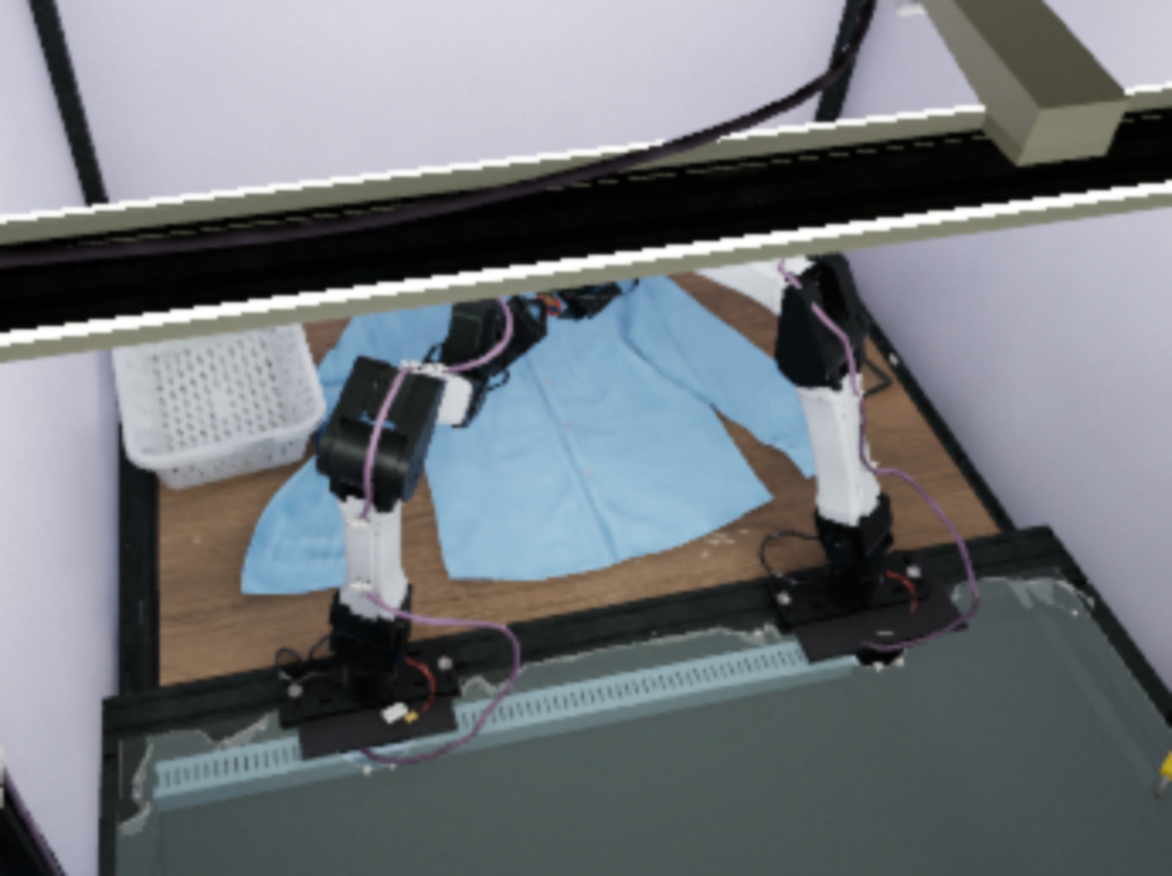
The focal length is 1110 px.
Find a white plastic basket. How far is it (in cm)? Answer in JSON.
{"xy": [283, 446], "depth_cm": 151.1}
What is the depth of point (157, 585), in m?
1.429
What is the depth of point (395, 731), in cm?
126.8
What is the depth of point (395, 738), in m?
1.262
